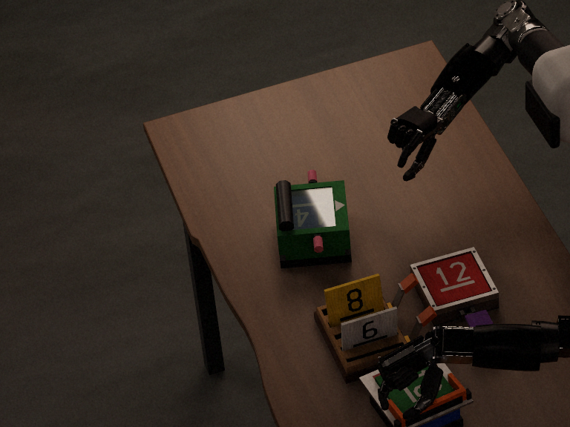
<question>Estimate the camera's range to the spot at 444,179.
Options: 1.70m | 1.02m | 4.67m | 2.81m</question>
<answer>4.67m</answer>
<question>Give an estimate of the distance between the red gauge at 461,276 and the jig at 477,315.
Options: 0.24m | 0.13m</question>
<answer>0.13m</answer>
<question>How long would a straight line from the spot at 124,382 to the white gauge at 387,327 be?
Options: 1.22m | 4.58m | 1.89m | 2.94m</question>
<answer>1.22m</answer>
<question>How far is the spot at 124,382 from where the picture was taken?
Options: 5.34m | 10.04m</question>
<answer>5.34m</answer>
<question>Compute the depth of the white gauge at 387,327 in camera coordinates.
Options: 2.46m | 4.28m</question>
<answer>4.28m</answer>
<question>In terms of depth, which comes first from the camera: the jig at 477,315 or the spot at 134,422?
Options: the jig at 477,315 | the spot at 134,422</question>
<answer>the jig at 477,315</answer>
<question>Would the green machine at 312,228 be more than 3m from the camera in this shot?
Options: Yes | No</question>
<answer>Yes</answer>
<question>Tell me how far into the scene the spot at 76,214 sits, measured from the camera.
Options: 5.77m | 10.54m | 3.16m | 19.27m</question>
<answer>5.77m</answer>
